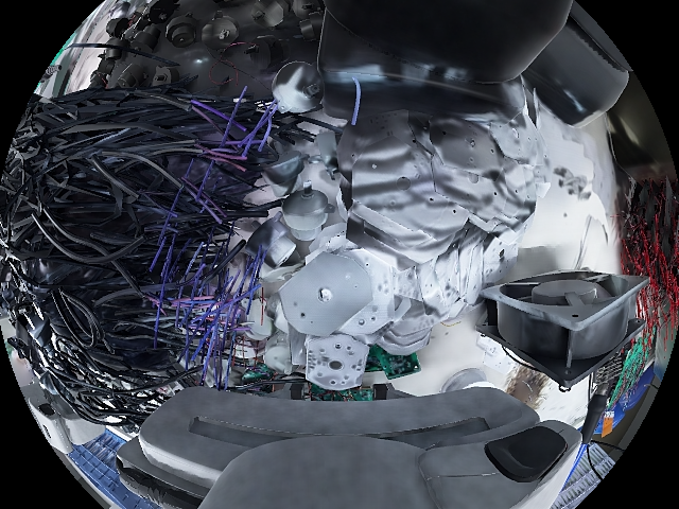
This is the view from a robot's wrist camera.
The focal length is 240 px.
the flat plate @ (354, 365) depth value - 169 mm
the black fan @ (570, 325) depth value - 74 mm
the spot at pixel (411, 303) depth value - 169 mm
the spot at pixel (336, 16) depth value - 99 mm
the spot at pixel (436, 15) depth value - 64 mm
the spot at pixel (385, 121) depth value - 142 mm
